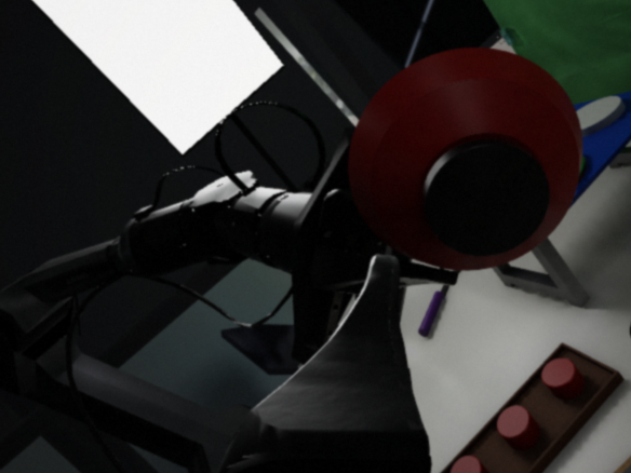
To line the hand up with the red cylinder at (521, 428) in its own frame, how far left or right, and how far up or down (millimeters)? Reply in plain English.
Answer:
To center the red cylinder at (521, 428) on the tool axis, the gripper moves 115 mm to the right and 314 mm down.
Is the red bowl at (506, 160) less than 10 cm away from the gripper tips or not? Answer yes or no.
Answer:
Yes
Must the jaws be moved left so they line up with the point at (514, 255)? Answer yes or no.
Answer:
No
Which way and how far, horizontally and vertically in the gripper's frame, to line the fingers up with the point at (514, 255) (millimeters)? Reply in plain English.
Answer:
To center the point at (514, 255) on the tool axis, the gripper moves 26 mm to the right and 32 mm down.
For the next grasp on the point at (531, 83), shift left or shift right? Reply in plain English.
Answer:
Relative to the gripper, the point at (531, 83) is on the right.
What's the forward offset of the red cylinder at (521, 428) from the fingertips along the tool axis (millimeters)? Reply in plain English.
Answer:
Only counting the approach direction, the red cylinder at (521, 428) is forward of the fingertip plane by 215 mm.
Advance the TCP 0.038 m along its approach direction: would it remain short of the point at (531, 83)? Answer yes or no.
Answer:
Yes
